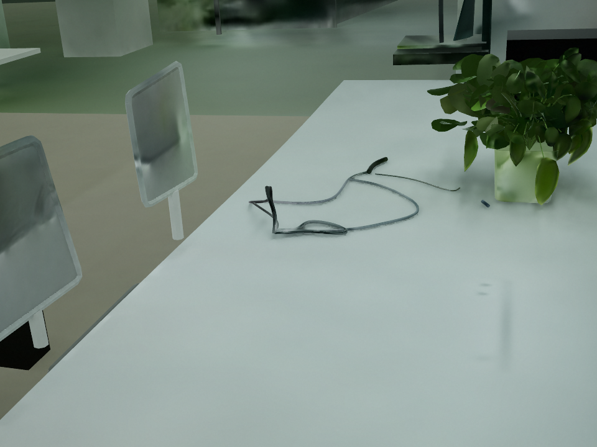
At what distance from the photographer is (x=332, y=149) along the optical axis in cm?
205.9

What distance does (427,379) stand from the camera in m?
1.01

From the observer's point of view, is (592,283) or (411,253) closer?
(592,283)

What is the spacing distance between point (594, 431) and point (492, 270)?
1.458ft

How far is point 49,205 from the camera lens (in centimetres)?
194.6

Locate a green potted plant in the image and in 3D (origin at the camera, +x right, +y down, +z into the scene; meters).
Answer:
(561, 98), at (0.530, -0.253, 1.534)

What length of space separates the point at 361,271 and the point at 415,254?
0.395 feet

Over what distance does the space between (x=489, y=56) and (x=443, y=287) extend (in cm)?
57.6

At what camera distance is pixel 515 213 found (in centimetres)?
155.7

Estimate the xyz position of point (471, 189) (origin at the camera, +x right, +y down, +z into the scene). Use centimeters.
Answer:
(38.9, -7.8, 170.7)

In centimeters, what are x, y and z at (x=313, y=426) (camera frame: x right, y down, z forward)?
(1.8, 25.1, 92.5)

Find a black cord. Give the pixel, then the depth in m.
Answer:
(271,202), 1.494 m

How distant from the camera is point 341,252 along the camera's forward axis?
4.633 ft

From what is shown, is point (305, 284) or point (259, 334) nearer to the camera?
point (259, 334)

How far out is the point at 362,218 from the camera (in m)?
1.57

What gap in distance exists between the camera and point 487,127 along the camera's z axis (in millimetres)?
1501

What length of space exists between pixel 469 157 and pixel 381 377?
0.67 meters

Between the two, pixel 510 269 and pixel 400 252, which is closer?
pixel 510 269

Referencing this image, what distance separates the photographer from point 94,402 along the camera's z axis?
38.97 inches
